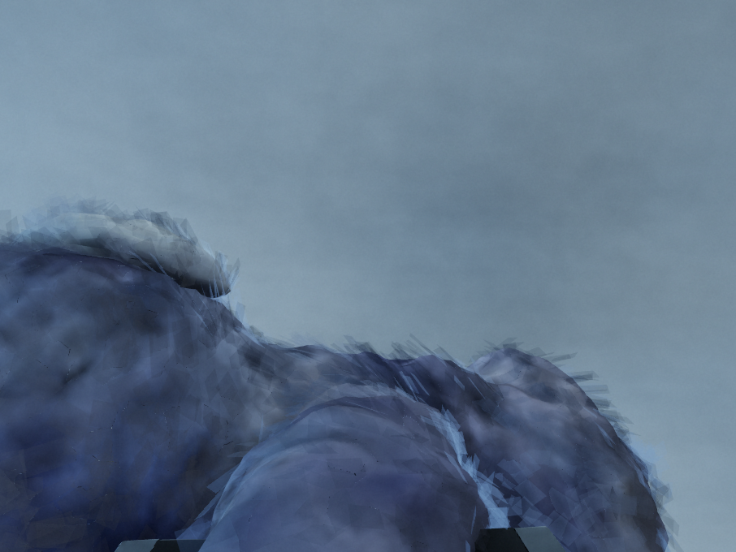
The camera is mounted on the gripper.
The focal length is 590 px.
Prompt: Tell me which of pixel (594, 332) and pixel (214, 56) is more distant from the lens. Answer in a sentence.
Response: The more distant is pixel (594, 332).

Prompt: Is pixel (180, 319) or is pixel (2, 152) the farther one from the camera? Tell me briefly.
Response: Probably pixel (2, 152).

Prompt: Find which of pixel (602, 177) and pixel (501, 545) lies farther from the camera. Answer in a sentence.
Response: That's pixel (602, 177).

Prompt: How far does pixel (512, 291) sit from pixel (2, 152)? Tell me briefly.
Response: Close to 221mm.

